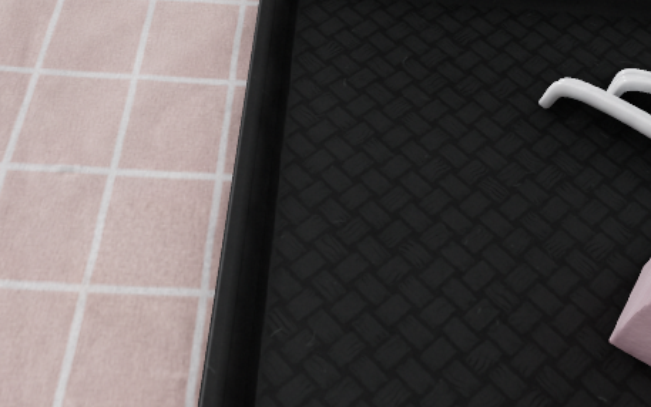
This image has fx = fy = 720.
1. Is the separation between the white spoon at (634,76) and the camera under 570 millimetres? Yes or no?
Yes.
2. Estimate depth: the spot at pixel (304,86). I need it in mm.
289
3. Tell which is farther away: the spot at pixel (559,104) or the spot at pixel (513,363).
spot at pixel (559,104)
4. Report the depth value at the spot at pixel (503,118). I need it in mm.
285
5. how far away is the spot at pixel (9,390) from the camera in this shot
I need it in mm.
220
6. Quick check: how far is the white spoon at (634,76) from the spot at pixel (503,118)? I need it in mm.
57
